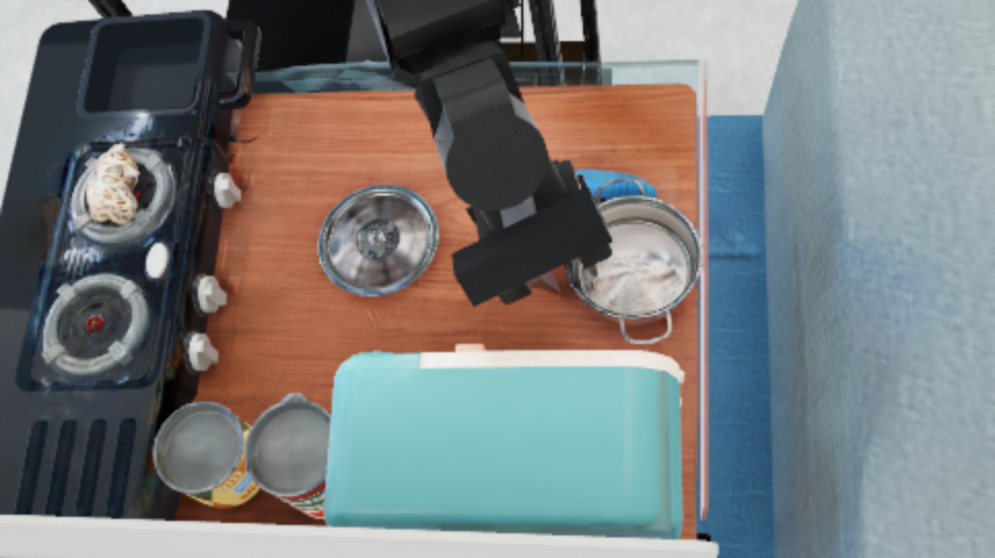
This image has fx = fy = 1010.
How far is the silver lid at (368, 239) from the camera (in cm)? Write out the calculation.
Physical size ~ 9.8 cm
Edges: (319, 239), (438, 239)
Size in pixels = 438 - 319 = 119 px
Depth = focal length * physical size / size in pixels = 1010 * 9.8 / 119 = 83.2 cm
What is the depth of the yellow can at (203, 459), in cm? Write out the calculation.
Physical size ~ 7.6 cm
Edges: (196, 401), (210, 506)
Size in pixels = sqrt((210 - 196)**2 + (506 - 401)**2) = 106 px
Depth = focal length * physical size / size in pixels = 1010 * 7.6 / 106 = 72.4 cm
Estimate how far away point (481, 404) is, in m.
0.580
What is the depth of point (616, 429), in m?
0.563
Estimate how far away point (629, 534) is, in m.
0.563
